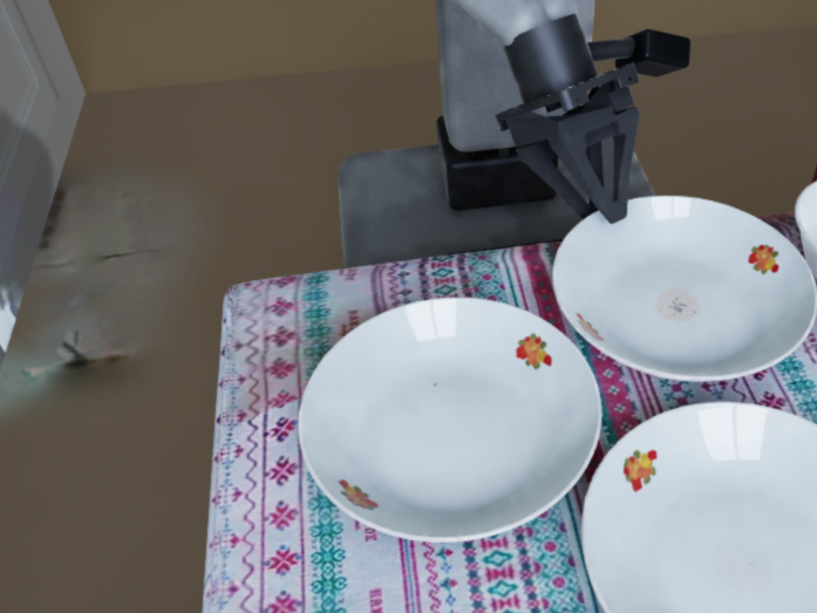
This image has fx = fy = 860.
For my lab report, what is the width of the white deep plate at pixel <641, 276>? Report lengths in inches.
7.0 inches

